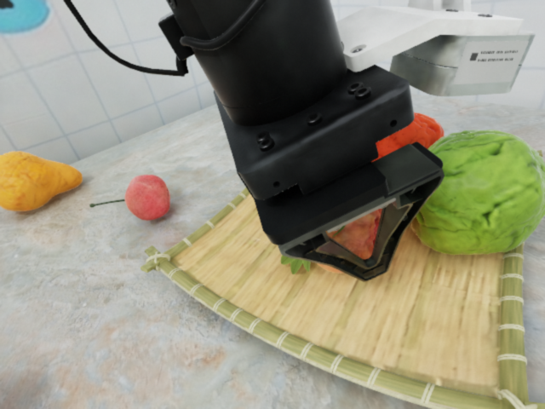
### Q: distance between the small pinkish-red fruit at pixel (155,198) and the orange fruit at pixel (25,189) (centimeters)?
around 16.5 centimetres

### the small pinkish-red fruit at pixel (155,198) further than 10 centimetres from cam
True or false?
true

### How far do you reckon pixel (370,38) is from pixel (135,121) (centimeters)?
around 52.6 centimetres

